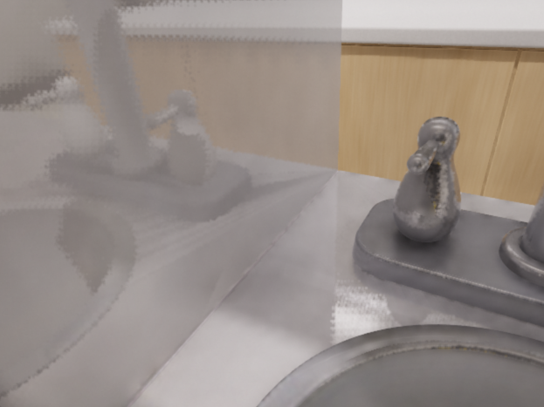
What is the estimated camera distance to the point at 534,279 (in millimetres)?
146

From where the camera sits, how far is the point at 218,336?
14.9 cm

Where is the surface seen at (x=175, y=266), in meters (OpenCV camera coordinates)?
(-0.033, 0.022, 0.135)

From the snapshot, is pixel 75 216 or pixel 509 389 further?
pixel 509 389

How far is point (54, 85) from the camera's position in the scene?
86 millimetres

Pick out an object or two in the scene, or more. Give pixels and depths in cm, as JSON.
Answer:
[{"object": "tap knob", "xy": [415, 208], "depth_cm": 16.1}]

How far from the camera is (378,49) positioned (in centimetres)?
65.3

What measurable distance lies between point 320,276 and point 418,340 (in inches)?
1.98

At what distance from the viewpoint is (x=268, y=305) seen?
161mm

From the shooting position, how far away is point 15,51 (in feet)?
0.26

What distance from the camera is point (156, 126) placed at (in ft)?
0.38

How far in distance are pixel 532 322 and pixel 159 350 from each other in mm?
138

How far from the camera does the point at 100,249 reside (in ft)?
0.35

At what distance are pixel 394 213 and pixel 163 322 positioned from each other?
4.22 inches

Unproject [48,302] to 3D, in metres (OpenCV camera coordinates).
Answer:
(-0.055, 0.025, 0.095)

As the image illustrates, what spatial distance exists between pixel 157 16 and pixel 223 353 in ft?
0.37

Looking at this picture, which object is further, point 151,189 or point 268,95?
point 268,95

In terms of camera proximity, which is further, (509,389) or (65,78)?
(509,389)
